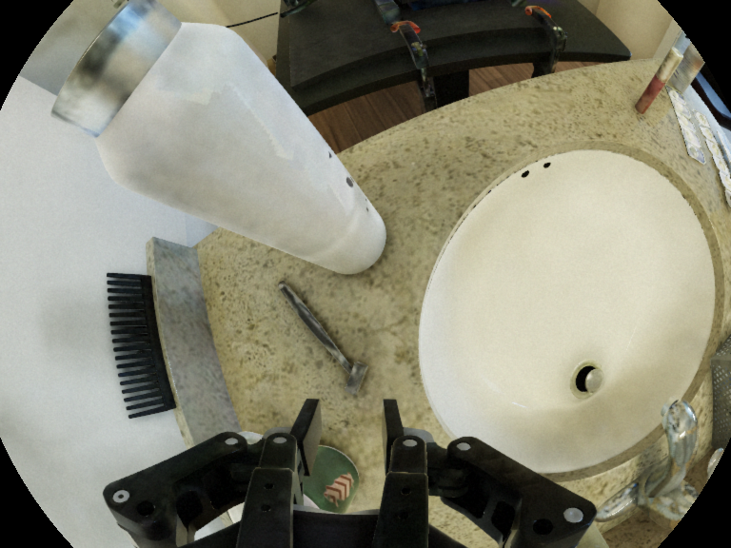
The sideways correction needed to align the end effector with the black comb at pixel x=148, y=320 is 228 mm left.
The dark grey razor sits 109 mm from the gripper's fingertips.
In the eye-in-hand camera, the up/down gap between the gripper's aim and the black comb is 22 mm up.
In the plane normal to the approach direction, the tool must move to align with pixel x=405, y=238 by 44 mm right and 105 mm up.
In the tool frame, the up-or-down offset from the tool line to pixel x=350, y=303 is 44 mm up.
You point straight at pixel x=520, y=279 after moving 224 mm right and 64 mm up.
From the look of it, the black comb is 231 mm from the camera.
